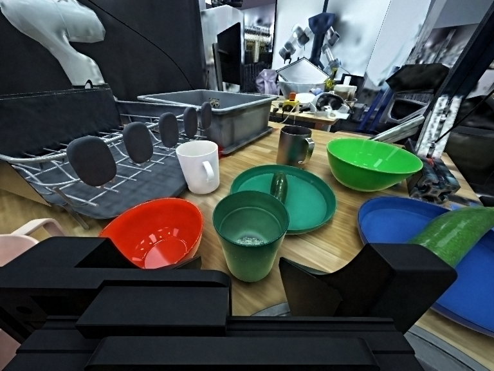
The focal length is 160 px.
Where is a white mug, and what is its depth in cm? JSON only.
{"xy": [204, 173], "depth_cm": 28.0}
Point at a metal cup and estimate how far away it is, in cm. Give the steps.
Pixel: (294, 151)
Edges: (278, 143), (313, 149)
Size in pixels = √((313 - 278)² + (149 - 143)²) = 36 px
Physical size ≈ 8.3 cm
Distance from the camera = focal length × physical size / size in pixels = 160 × 8.3 / 36 = 36.9 cm
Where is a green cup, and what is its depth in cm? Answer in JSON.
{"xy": [254, 214], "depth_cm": 20.3}
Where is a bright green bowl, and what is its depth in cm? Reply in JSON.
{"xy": [384, 160], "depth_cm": 35.1}
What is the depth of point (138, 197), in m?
0.27
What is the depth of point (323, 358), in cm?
2.7
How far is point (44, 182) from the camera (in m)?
0.29
